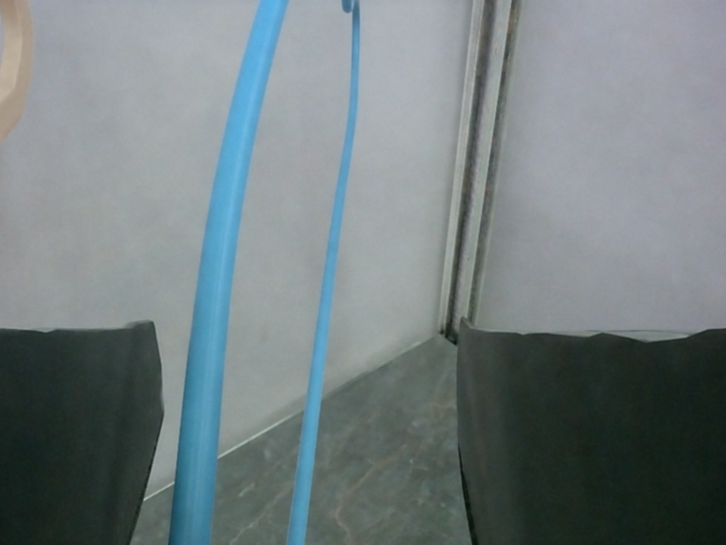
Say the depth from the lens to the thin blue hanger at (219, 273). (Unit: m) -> 0.074
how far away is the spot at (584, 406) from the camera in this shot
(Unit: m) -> 0.042
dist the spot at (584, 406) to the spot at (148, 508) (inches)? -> 22.7
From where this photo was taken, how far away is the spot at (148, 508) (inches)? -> 22.1
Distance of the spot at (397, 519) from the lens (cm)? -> 55.7
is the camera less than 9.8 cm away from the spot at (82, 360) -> yep
